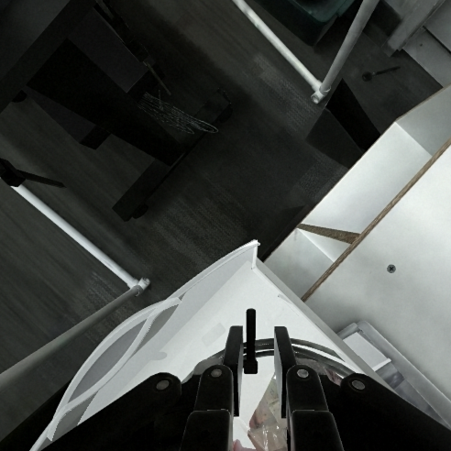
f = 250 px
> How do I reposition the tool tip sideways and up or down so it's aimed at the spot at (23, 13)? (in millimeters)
246 millimetres left and 280 millimetres up, then it's aligned.
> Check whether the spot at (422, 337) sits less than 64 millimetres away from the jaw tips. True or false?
false
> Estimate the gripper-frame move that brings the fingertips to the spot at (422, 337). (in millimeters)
The fingertips will meet the spot at (422, 337) after a gripper-frame move of 137 millimetres right, 33 millimetres down and 67 millimetres forward.
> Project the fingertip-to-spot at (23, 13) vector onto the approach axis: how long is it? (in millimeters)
Approx. 130 millimetres.
